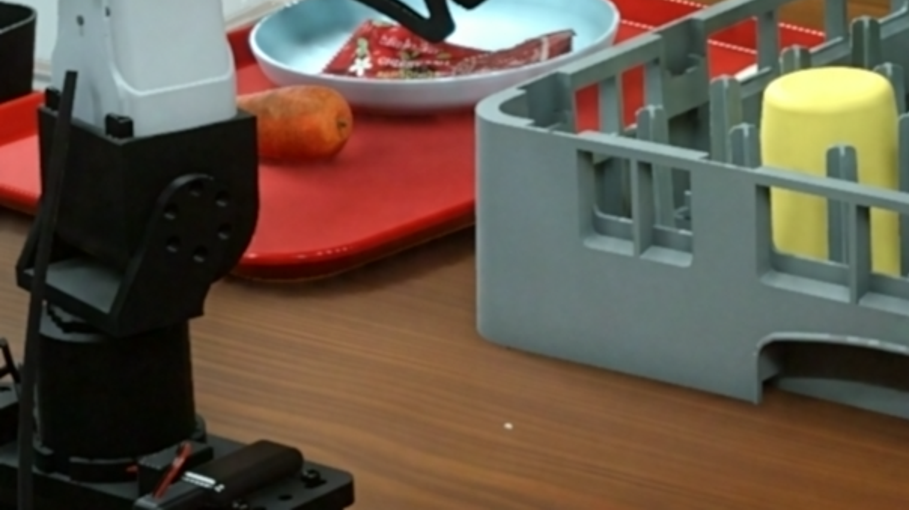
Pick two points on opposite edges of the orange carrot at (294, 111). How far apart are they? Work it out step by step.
Real size ≈ 3.5 cm
Edges: (294, 85), (294, 159)
Size in pixels = 159 - 85 = 74 px
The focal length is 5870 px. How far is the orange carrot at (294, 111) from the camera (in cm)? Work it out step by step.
Distance from the camera = focal length * real size / size in pixels = 5870 * 3.5 / 74 = 277.6 cm
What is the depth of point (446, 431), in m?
2.481
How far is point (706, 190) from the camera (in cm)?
248.8
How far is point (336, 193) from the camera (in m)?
2.778
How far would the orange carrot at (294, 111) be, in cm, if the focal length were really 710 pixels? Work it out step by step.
Distance from the camera = focal length * real size / size in pixels = 710 * 3.5 / 74 = 33.6 cm
